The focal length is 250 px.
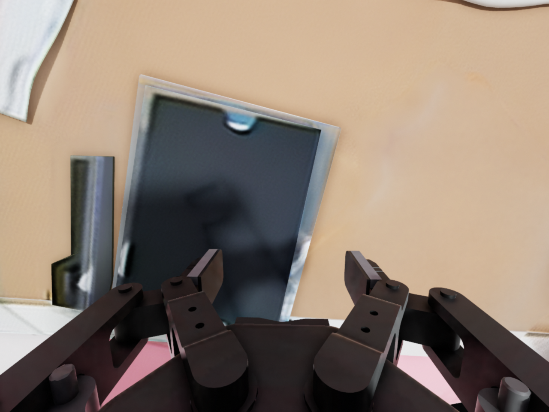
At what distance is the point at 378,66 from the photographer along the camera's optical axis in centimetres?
21.0

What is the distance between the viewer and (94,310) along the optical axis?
86mm

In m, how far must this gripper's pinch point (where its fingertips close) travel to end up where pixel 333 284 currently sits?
0.12

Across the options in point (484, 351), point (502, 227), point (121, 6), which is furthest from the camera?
point (502, 227)

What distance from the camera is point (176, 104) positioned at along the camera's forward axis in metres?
0.20

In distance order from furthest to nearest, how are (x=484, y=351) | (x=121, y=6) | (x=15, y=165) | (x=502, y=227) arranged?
(x=502, y=227) → (x=15, y=165) → (x=121, y=6) → (x=484, y=351)

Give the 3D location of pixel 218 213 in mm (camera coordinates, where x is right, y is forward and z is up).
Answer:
(-48, 213, -7)

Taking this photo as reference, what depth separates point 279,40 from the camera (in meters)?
0.20

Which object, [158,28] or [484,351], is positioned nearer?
[484,351]

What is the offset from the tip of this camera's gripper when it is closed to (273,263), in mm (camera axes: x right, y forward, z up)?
(-6, 74, -17)

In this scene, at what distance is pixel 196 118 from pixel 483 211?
0.904 feet

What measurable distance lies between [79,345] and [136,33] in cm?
22.8

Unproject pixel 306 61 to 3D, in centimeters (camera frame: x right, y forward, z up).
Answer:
(2.6, 20.7, 12.1)

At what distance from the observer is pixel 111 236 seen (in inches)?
9.08

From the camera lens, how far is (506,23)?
20.5 centimetres

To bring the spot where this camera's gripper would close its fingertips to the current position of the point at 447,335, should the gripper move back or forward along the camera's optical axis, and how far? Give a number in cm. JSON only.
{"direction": "back", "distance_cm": 5.9}

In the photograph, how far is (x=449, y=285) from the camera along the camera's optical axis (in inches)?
9.97

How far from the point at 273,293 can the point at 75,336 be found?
0.565 ft

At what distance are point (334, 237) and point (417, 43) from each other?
0.18 meters

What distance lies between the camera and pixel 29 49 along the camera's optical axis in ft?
0.62

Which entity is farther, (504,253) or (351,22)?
(504,253)

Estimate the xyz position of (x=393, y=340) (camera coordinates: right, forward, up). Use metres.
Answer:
(0.038, 0.078, -0.042)

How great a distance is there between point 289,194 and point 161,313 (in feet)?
0.45

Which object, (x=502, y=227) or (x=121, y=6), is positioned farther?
(x=502, y=227)

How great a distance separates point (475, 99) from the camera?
21.7 centimetres

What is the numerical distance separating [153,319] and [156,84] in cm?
18.2

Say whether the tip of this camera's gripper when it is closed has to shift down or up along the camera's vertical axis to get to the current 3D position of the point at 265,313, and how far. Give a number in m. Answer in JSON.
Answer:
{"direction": "down", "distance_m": 0.066}
